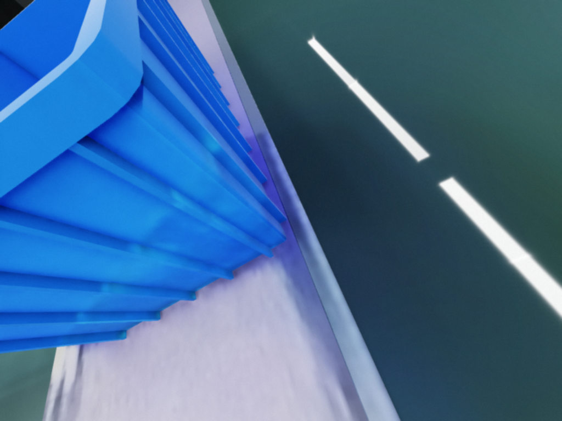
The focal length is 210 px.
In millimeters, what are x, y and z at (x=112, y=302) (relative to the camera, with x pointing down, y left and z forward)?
(79, 145, 184)

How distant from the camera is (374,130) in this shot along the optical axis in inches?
9.50

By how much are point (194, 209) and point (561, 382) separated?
0.776 ft

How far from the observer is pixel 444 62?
245 millimetres

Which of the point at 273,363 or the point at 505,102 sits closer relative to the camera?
the point at 273,363

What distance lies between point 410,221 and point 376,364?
117 millimetres

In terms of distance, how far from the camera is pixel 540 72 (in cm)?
20.2

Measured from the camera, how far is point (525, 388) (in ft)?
0.425

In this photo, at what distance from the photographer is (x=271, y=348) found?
187 millimetres

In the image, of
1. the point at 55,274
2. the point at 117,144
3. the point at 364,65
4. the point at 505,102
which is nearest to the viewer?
the point at 117,144

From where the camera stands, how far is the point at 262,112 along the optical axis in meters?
0.326

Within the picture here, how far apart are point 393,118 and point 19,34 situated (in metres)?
0.531

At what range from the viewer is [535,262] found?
0.493 ft

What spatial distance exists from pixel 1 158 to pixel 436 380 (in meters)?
0.245

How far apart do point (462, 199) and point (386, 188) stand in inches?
2.33

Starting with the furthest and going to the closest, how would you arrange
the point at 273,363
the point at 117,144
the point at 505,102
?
the point at 505,102 → the point at 273,363 → the point at 117,144

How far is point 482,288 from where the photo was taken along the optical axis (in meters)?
0.155

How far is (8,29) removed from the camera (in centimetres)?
30.3

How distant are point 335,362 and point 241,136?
254 mm

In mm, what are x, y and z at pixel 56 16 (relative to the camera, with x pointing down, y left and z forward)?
(-281, 325, 310)

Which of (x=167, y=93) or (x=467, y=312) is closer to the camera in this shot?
(x=167, y=93)

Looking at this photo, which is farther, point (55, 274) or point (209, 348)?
point (209, 348)

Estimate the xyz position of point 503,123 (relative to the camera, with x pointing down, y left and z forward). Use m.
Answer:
(-0.079, -0.203, 0.195)
